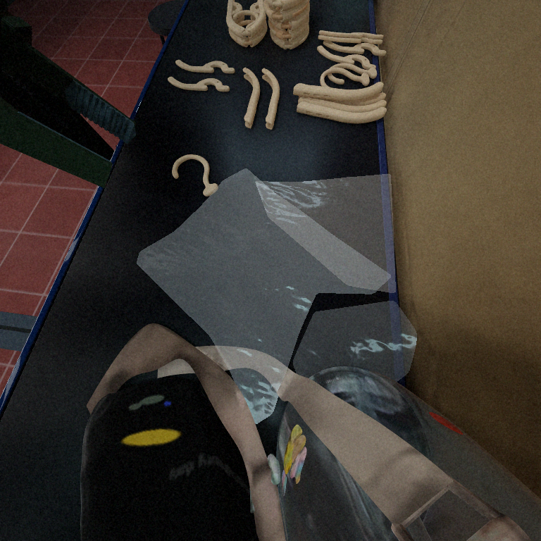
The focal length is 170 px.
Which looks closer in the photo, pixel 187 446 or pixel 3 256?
pixel 187 446

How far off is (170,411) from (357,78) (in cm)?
50.0

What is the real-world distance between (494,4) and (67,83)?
0.359 metres

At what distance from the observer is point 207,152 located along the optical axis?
251mm

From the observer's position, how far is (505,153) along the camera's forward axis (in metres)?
0.114

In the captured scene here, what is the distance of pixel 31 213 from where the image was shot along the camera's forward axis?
1.128m

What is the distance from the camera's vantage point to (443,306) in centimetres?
14.5

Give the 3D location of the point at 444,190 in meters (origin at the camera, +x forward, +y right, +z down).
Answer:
(0.156, 0.157, -0.072)

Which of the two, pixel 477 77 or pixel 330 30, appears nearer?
pixel 477 77

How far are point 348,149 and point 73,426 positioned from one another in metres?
0.438

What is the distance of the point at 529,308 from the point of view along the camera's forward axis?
95 mm

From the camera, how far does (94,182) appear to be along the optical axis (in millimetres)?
143

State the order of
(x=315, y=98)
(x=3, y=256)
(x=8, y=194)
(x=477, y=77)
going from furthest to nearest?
(x=8, y=194) → (x=3, y=256) → (x=315, y=98) → (x=477, y=77)

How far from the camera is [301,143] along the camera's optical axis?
0.823ft

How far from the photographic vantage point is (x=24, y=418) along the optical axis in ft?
0.532

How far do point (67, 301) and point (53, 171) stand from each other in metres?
1.831

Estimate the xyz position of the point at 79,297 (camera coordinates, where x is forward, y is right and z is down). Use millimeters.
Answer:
(194, -215, 30)

